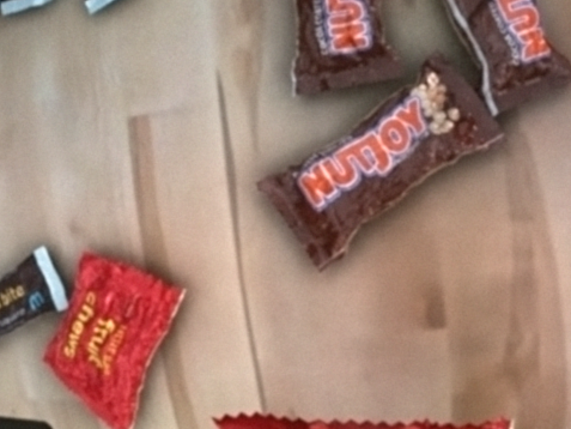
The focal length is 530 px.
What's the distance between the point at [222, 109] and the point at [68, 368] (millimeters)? 143 millimeters
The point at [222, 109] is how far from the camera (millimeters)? 233 millimeters
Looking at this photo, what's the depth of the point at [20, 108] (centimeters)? 24.8 centimeters
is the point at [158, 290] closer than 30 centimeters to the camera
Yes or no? yes
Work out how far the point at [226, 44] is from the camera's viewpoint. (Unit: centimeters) 23.1 centimeters
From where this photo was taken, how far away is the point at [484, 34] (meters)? 0.197 meters
